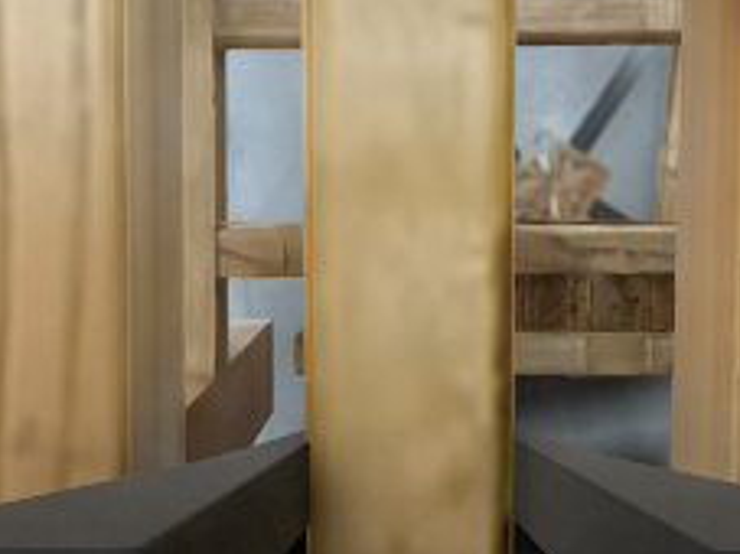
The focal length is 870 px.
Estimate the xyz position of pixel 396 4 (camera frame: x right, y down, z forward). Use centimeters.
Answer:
(0.3, -3.1, 9.7)

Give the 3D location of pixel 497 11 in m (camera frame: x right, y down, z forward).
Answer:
(0.015, -0.030, 0.096)

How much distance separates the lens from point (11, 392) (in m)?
0.104

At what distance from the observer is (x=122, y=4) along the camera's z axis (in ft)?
0.324

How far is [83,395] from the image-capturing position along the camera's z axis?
0.340ft

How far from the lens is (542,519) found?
90 millimetres

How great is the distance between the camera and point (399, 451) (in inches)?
4.05

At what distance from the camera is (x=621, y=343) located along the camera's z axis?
0.401 meters

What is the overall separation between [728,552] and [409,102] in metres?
0.063

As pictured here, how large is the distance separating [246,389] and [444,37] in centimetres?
38.0

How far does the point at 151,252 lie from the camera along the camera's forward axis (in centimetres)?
11.0

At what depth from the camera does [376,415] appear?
10.2 cm

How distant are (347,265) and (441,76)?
0.024 m

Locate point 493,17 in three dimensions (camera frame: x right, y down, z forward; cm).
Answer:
(1.4, -3.0, 9.6)

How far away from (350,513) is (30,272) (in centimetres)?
4.6

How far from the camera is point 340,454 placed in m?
0.103
